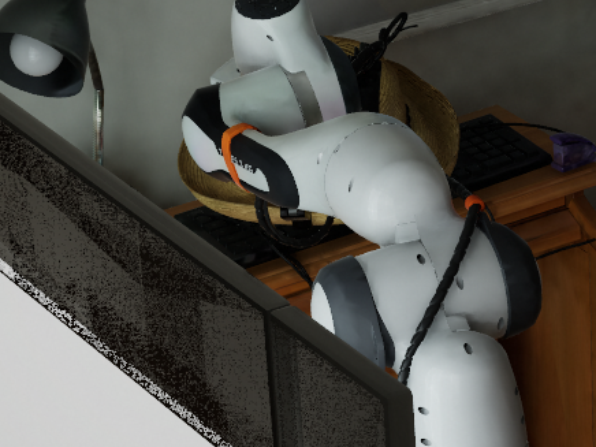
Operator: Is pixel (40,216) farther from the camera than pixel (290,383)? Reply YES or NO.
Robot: YES
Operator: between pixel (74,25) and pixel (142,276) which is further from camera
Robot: Pixel (74,25)
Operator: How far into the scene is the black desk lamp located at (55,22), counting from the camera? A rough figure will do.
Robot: 379 centimetres
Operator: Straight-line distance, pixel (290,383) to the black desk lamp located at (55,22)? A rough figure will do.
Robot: 181 centimetres
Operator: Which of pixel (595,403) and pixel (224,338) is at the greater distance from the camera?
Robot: Pixel (595,403)
